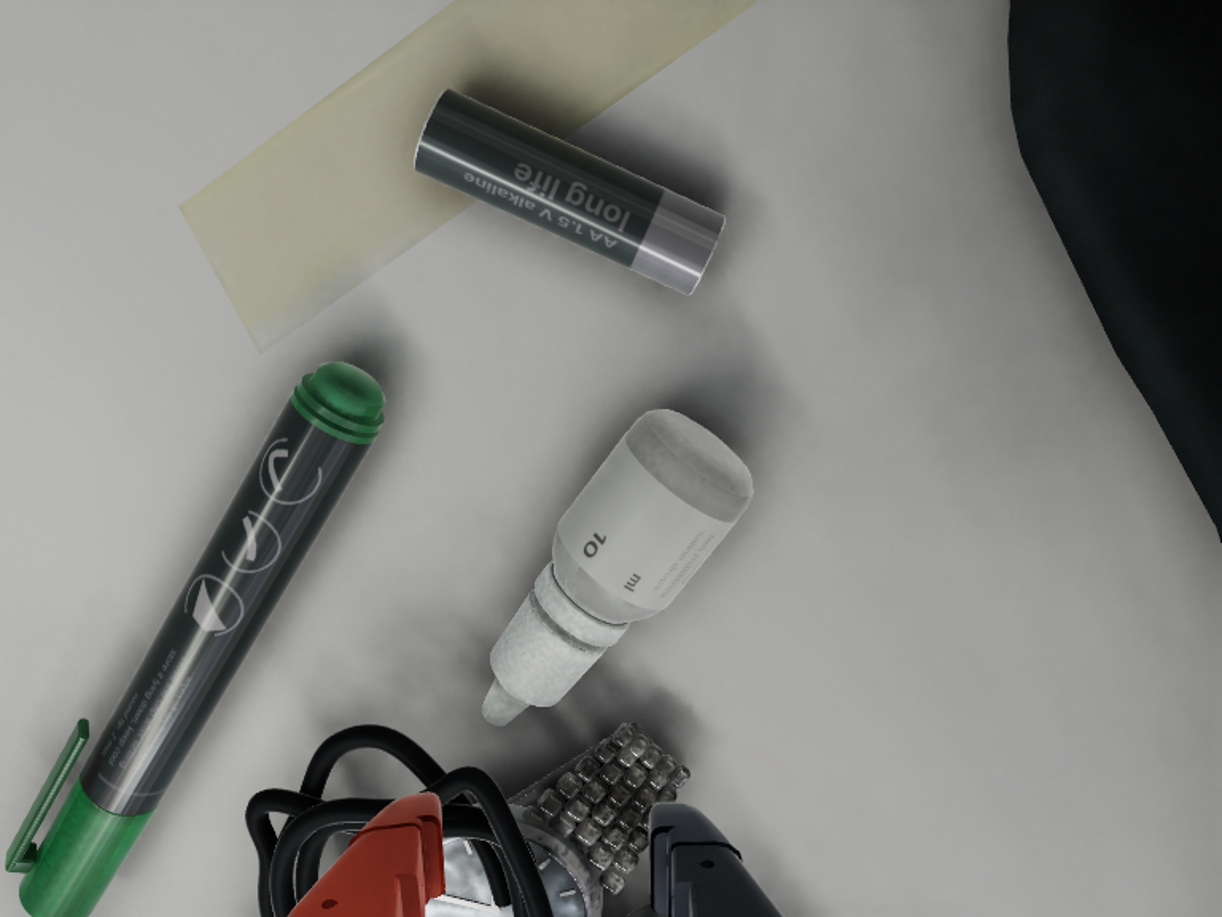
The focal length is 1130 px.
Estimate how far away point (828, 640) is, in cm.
20.8
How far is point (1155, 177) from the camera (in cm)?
13.7
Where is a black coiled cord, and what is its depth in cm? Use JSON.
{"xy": [307, 806], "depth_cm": 20.1}
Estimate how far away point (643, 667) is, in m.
0.212
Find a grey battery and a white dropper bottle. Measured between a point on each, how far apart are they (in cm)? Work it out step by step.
Grey battery: at (465, 155), depth ~ 17.2 cm
White dropper bottle: at (651, 545), depth ~ 17.9 cm
Gap in the image plane ~ 6.6 cm
Depth gap = 17.9 - 17.2 = 0.7 cm
Straight-line distance = sqrt(gap in the image plane**2 + depth gap**2) = sqrt(6.6**2 + 0.7**2) = 6.6 cm
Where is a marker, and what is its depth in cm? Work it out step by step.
Location: (155, 702)
Opposite edges: (194, 567), (273, 612)
Span in the image = sqrt((273 - 194)**2 + (612 - 567)**2) = 91 px
Actual span ~ 1.6 cm
Depth = focal length * actual span / span in the image = 1130 * 1.6 / 91 = 19.9 cm
